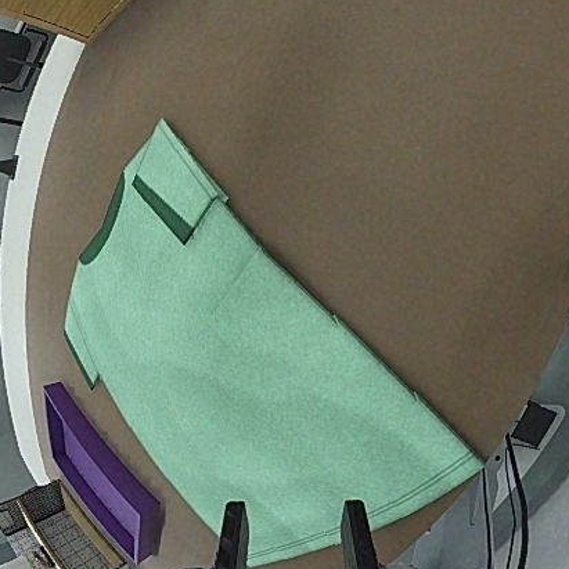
Operator: distance from camera to the box at pixel 130,526?
Robot: The box at pixel 130,526 sits about 0.391 m away.
Operator: Which object lies further away from the lens, the surface at 463,11 or the surface at 143,564?
Robot: the surface at 143,564
Operator: How far is the surface at 211,409 beyond the surface at 439,326 as seen from the camera?
Robot: Just about 0.085 m.
